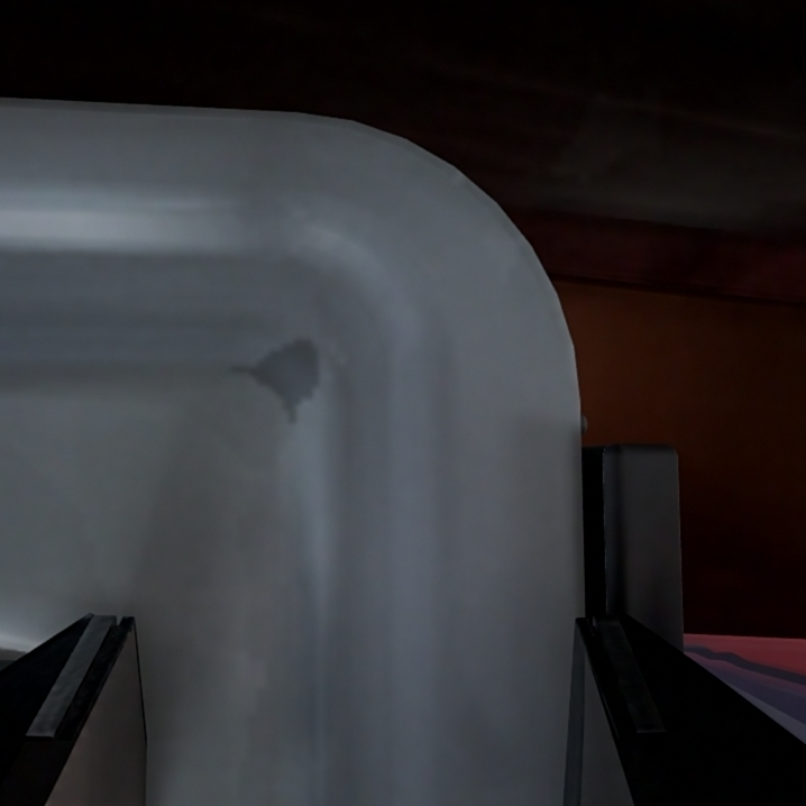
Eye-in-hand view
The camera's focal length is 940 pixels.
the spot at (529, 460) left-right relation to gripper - Right.
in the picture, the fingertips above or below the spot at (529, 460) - Below.
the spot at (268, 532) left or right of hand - Left.
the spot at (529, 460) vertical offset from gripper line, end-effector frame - Up by 2.5 cm.
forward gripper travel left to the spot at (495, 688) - 0.6 cm.
